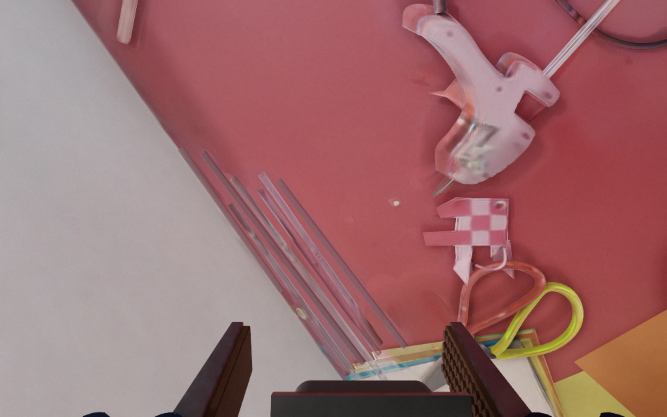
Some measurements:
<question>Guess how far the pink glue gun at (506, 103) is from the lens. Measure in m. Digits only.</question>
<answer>0.32</answer>
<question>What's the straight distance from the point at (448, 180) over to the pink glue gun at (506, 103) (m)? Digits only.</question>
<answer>0.08</answer>
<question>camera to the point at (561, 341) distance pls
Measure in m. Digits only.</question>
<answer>0.40</answer>
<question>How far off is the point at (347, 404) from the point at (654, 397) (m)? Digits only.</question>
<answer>0.49</answer>
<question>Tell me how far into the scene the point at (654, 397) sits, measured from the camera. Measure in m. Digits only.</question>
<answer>0.40</answer>
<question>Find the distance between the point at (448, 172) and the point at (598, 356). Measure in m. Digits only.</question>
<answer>0.24</answer>
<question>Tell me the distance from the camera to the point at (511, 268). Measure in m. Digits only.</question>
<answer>0.38</answer>
